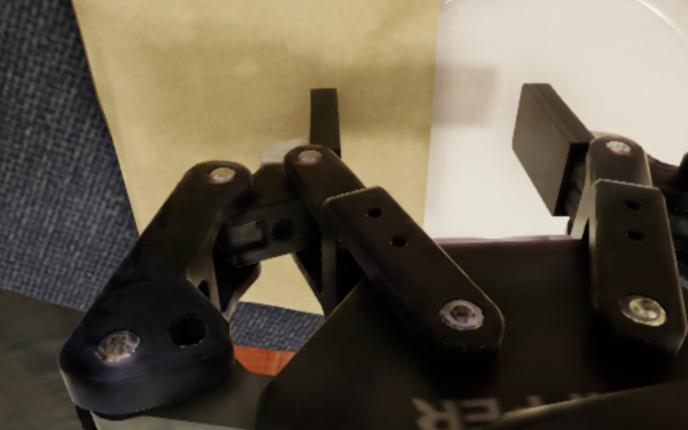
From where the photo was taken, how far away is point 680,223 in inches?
5.16

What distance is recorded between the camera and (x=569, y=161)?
13.8 centimetres

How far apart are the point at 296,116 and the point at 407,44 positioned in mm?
40

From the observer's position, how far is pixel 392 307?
0.292ft

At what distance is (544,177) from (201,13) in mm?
105

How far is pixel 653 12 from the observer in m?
0.17

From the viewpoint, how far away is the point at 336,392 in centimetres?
7.9

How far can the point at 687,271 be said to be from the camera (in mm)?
132

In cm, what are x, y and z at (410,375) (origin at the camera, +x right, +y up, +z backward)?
(0.9, -2.2, -8.1)

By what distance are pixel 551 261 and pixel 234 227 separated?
2.46 inches

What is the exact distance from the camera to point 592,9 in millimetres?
168

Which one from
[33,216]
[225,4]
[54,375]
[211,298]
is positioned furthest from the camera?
[54,375]

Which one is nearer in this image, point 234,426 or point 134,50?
point 234,426

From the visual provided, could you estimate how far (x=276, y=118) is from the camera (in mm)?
182

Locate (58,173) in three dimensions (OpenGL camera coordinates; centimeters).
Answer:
(-10.1, 1.5, -20.5)

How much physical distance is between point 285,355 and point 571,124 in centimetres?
56.2

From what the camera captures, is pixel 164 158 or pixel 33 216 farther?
pixel 33 216

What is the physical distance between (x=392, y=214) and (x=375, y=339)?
2.4cm

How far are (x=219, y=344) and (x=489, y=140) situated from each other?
0.13 metres

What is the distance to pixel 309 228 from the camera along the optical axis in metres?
0.13

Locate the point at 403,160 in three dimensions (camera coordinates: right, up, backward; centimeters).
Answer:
(1.9, 1.8, -18.8)

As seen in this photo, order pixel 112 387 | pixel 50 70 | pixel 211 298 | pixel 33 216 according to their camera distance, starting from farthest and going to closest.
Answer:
1. pixel 33 216
2. pixel 50 70
3. pixel 211 298
4. pixel 112 387

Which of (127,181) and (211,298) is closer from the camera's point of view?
(211,298)
